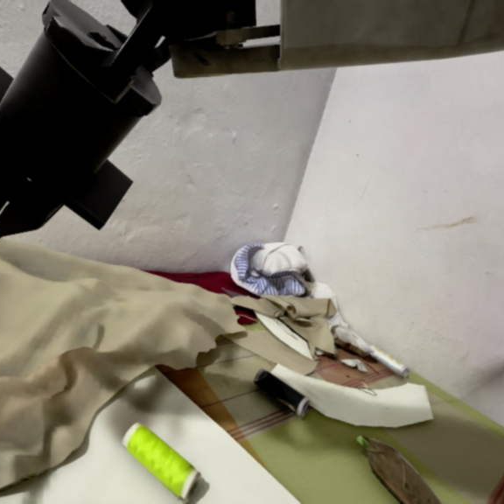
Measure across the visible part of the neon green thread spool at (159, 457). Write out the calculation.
Physical span: about 6.7 cm
Edges: (128, 429), (195, 491)
Span in the image = sqrt((195 - 128)^2 + (491 - 429)^2) = 91 px
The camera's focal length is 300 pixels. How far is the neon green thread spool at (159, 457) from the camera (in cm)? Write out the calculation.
Distance from the camera = focal length * physical span / span in the image = 300 * 6.7 / 91 = 22.1 cm
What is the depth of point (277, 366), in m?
0.416
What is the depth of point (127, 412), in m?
0.275
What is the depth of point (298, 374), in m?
0.409
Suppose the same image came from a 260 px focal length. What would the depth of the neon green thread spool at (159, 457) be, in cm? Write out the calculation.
Distance from the camera = focal length * physical span / span in the image = 260 * 6.7 / 91 = 19.1 cm
